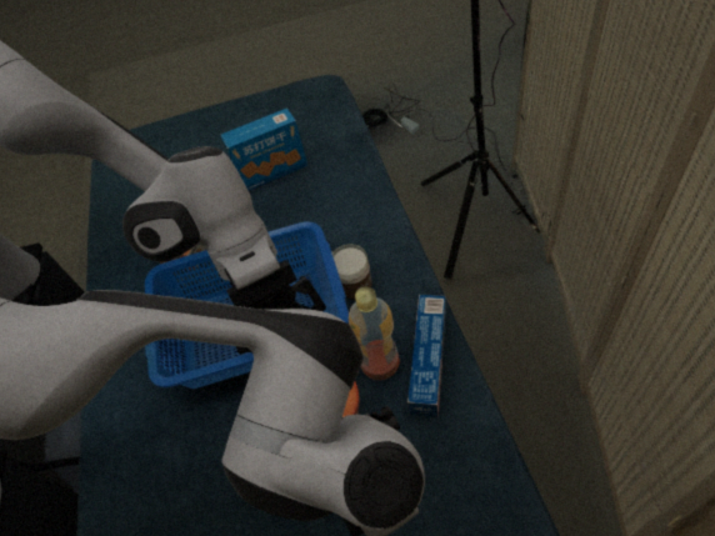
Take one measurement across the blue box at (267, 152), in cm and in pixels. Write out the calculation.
Physical span ≈ 14.5 cm
Edges: (255, 120), (278, 178)
Apparent span = √((278 - 255)² + (178 - 120)²) = 62 px
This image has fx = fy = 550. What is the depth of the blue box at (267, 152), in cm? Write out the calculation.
Distance from the camera = focal length · physical span / apparent span = 550 · 14.5 / 62 = 128.6 cm
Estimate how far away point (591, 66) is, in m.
1.369
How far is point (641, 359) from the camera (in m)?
1.210
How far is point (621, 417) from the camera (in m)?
1.364
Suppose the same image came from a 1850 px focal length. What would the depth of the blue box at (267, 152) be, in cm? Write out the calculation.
Distance from the camera = focal length · physical span / apparent span = 1850 · 14.5 / 62 = 432.7 cm
